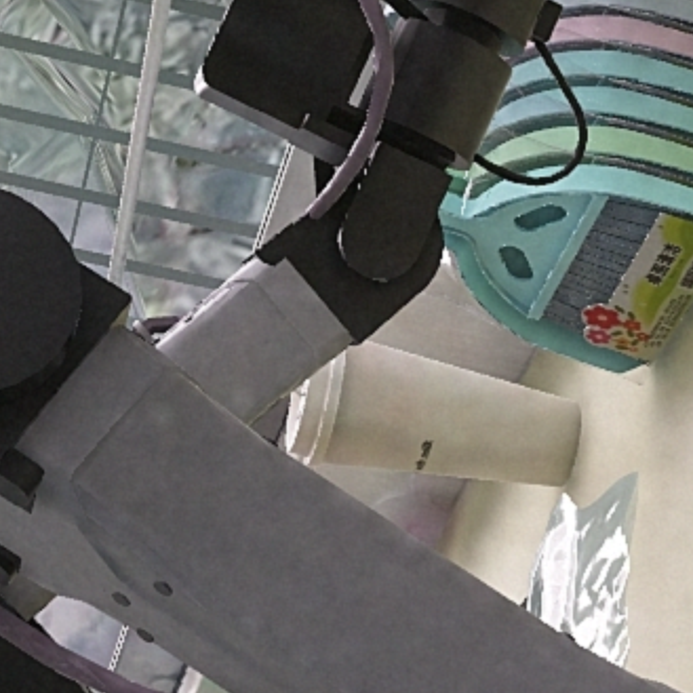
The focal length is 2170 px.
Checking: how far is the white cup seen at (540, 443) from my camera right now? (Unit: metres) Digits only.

1.396

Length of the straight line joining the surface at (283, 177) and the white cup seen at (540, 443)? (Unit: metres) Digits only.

0.307

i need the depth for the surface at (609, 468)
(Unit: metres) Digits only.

1.318

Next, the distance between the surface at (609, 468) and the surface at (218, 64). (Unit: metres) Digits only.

0.484

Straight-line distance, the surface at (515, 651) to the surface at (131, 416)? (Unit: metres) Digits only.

0.115

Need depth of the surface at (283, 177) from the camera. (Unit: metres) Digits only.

1.572

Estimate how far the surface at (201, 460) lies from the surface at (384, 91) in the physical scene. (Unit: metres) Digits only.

0.356

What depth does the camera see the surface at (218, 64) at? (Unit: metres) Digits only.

0.931

